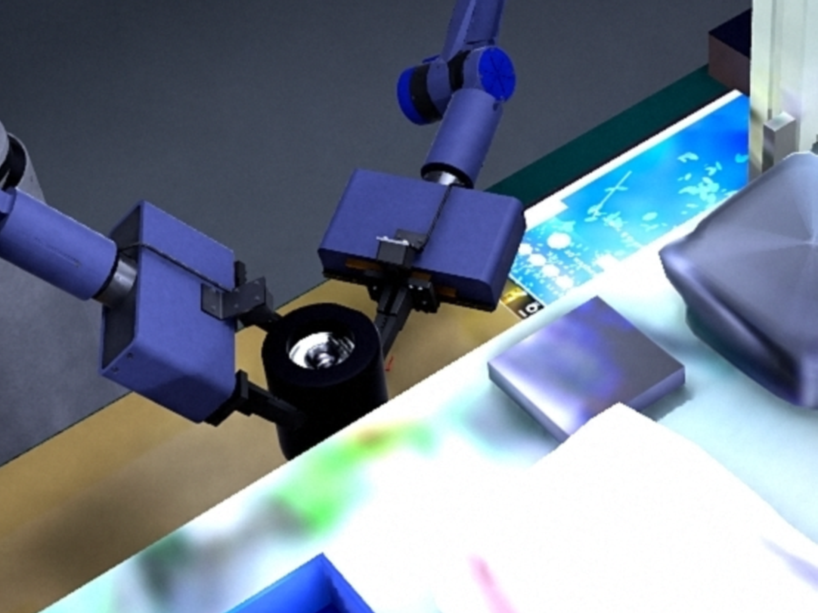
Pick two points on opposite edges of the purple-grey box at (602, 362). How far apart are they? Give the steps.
True span ≈ 8.3 cm
Edges: (524, 410), (648, 335)
Span in pixels = √((648 − 524)² + (410 − 335)²) = 145 px
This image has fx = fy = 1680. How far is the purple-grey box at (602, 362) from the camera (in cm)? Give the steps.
Distance = focal length × true span / span in pixels = 1680 × 8.3 / 145 = 96.2 cm
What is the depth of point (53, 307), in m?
1.797
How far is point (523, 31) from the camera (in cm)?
314.3
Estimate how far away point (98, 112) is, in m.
3.158
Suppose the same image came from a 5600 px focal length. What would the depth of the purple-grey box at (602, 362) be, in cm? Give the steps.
Distance = focal length × true span / span in pixels = 5600 × 8.3 / 145 = 320.6 cm
